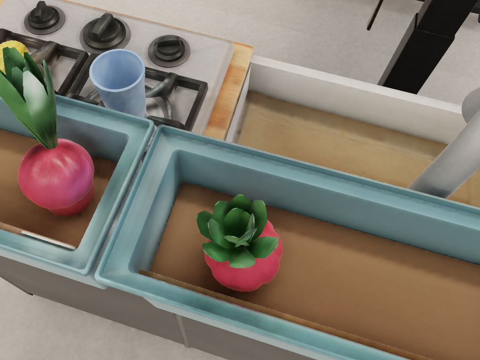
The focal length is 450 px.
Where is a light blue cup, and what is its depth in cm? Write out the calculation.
Pixel: (126, 70)
Edges: (93, 84), (144, 82)
Apparent span = sqrt((144 - 93)^2 + (84 - 82)^2) = 51 px
Real span: about 4.6 cm
Depth = focal length * real span / apparent span = 450 * 4.6 / 51 = 40.6 cm
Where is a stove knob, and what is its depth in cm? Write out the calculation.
Pixel: (100, 30)
Edges: (86, 44), (122, 22)
Apparent span = sqrt((122 - 86)^2 + (44 - 22)^2) = 42 px
Real span: about 5.0 cm
Depth = focal length * real span / apparent span = 450 * 5.0 / 42 = 53.6 cm
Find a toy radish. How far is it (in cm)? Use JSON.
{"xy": [45, 178], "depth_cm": 26.5}
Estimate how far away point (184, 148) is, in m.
0.287
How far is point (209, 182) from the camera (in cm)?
31.2
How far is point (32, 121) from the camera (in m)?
0.251
